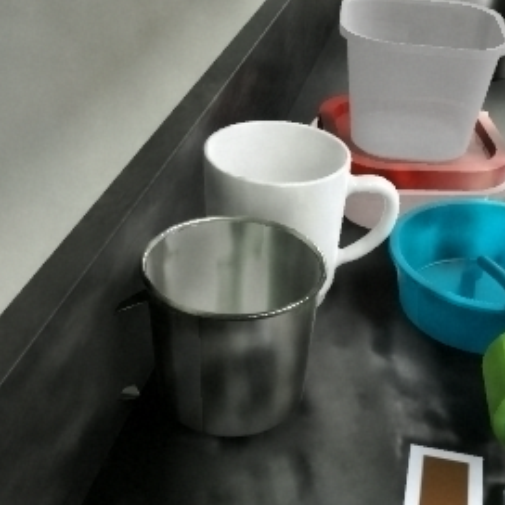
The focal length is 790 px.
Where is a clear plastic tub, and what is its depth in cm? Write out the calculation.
Location: (396, 114)
Edge pixels: (349, 72), (488, 86)
Size in the image = sqrt((488 - 349)^2 + (86 - 72)^2) = 140 px
Physical size: about 8.6 cm
Depth = focal length * physical size / size in the image = 790 * 8.6 / 140 = 48.5 cm
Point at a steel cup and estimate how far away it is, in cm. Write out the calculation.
Location: (199, 275)
Edge pixels: (193, 430), (236, 215)
Size in the image = sqrt((236 - 193)^2 + (430 - 215)^2) = 219 px
Physical size: about 10.7 cm
Depth = focal length * physical size / size in the image = 790 * 10.7 / 219 = 38.6 cm
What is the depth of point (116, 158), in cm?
35.3
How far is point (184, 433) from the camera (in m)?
0.38
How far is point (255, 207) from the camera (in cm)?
40.2
